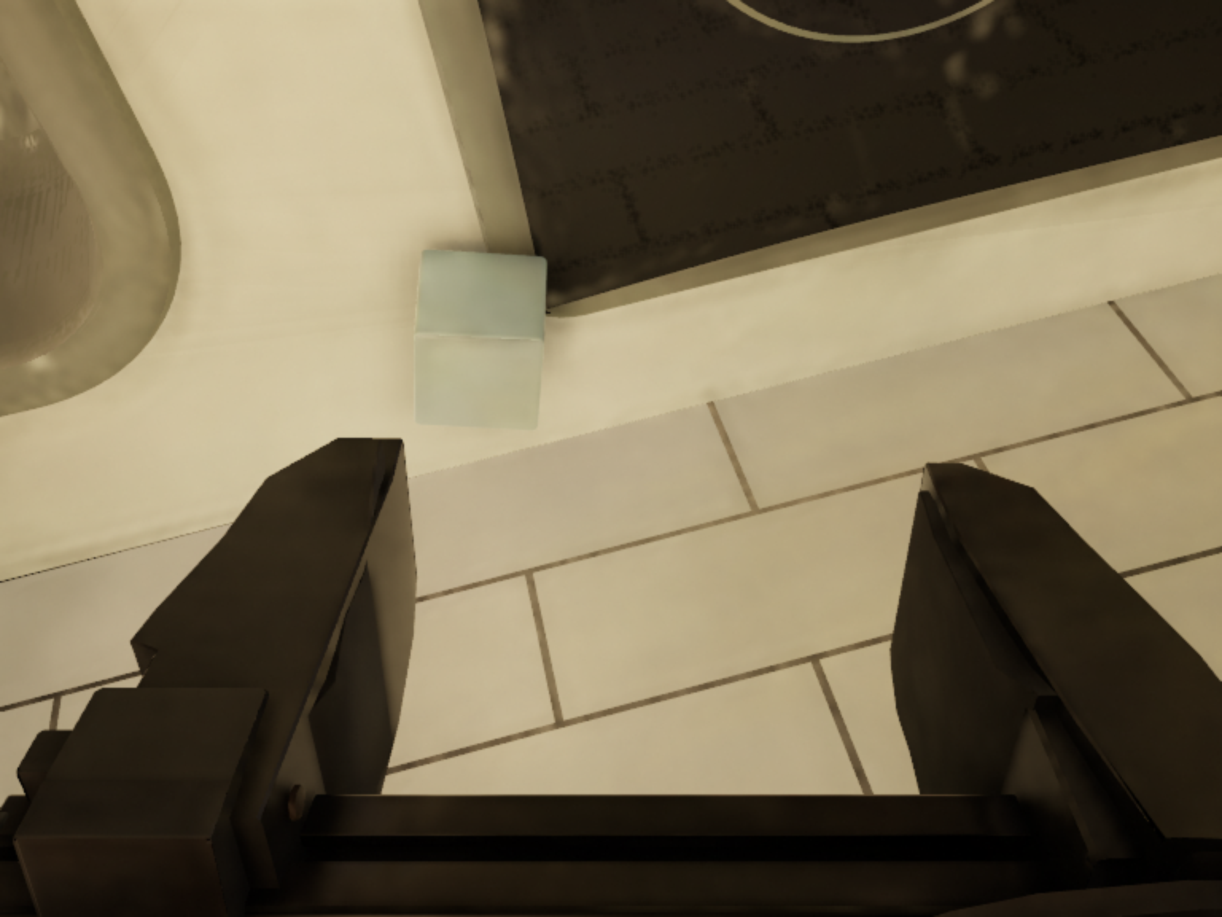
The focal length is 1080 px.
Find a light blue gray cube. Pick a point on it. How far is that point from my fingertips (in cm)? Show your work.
Where the fingertips would meet: at (651, 527), depth ~ 11.6 cm
Light blue gray cube: at (497, 312), depth ~ 19.5 cm
Forward = object depth - fingertip depth = 19.5 - 11.6 = 7.9 cm
Right of the fingertips ~ -2.5 cm
Down from the fingertips ~ -3.4 cm
Total distance = sqrt(forward**2 + right**2 + down**2) = sqrt(7.9**2 + (-2.5)**2 + (-3.4)**2) = 9.0 cm
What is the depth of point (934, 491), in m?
0.10
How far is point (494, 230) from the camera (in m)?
0.20
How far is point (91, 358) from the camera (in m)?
0.20
